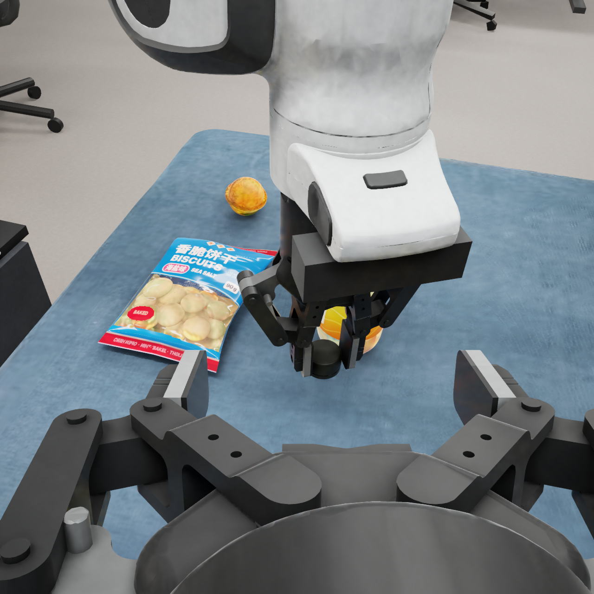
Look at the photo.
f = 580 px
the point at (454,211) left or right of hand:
right
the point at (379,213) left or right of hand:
right
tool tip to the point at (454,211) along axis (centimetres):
9
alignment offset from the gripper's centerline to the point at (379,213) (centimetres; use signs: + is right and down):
(3, -4)
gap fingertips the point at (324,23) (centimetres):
15
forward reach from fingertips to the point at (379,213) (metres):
0.08
